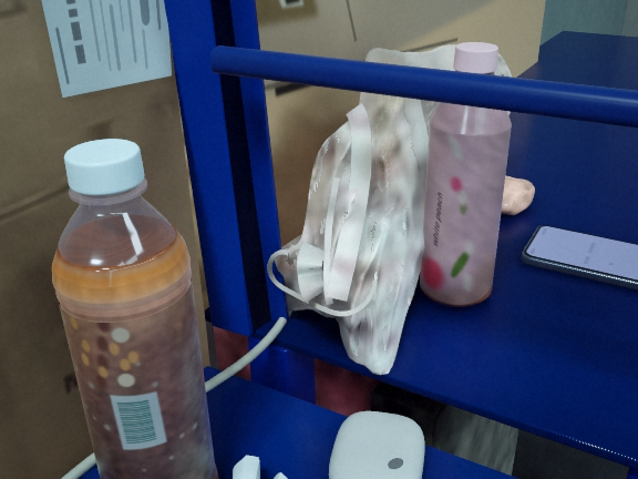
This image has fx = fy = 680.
Find the real distance, not the image one, between the plastic bottle near 150,316 and the pink bottle near 449,236.
[A] 0.286 m [B] 0.097 m [C] 0.139 m [D] 0.199 m
-> [A] 0.286 m
Find the real distance, not the image one, between point 485,216 and point 194,139.
[A] 0.052 m [B] 0.227 m [C] 0.025 m [D] 0.109 m
-> [B] 0.227 m
Find the real distance, not the image one, between point 288,148 and point 21,203.
[A] 0.643 m [B] 0.309 m
-> [B] 0.309 m
Find the real distance, not the image one, between point 30,98 and point 207,150.
[A] 0.124 m [B] 0.057 m
-> [A] 0.124 m
